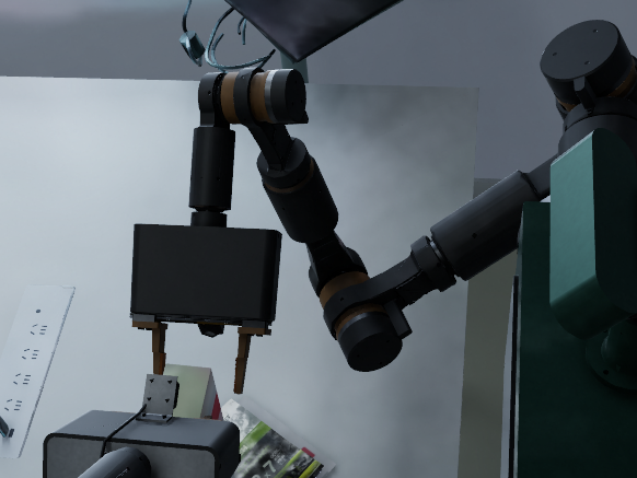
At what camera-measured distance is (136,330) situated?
155.0cm

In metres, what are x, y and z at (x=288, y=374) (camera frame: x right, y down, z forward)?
(-0.040, 0.181, 1.485)

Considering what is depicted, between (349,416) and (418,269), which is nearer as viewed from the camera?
(418,269)

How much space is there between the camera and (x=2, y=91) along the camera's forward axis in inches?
74.71

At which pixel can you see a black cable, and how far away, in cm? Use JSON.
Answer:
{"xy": [3, 430], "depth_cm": 144.3}

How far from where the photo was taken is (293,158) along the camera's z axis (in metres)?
1.164

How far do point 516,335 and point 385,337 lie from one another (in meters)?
0.301

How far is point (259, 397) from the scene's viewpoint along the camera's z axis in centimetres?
146.5

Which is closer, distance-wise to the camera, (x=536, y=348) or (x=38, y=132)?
(x=536, y=348)

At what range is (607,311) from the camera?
70.8 cm

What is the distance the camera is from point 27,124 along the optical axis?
1840mm

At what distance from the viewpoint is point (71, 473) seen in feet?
2.872

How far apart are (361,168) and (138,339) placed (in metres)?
0.437

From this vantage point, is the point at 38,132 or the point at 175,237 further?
the point at 38,132

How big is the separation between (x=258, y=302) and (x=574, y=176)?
38.5 cm

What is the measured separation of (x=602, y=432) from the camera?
32.81 inches

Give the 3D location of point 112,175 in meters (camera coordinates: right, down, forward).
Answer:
(-0.323, -0.099, 1.749)

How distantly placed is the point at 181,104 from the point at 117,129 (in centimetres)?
11.2
